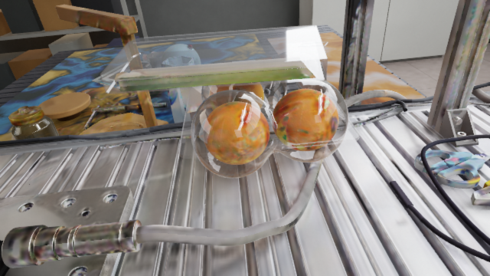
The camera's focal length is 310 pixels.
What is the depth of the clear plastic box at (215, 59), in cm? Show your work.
True size: about 24.3 cm
Edge pixels: (107, 66), (325, 52)
Size in pixels = sqrt((325 - 107)^2 + (66 - 52)^2) = 218 px
Depth = focal length * true size / size in pixels = 310 * 24.3 / 218 = 34.6 cm
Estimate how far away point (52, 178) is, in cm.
40.3
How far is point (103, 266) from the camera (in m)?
0.260
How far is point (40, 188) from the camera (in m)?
0.381
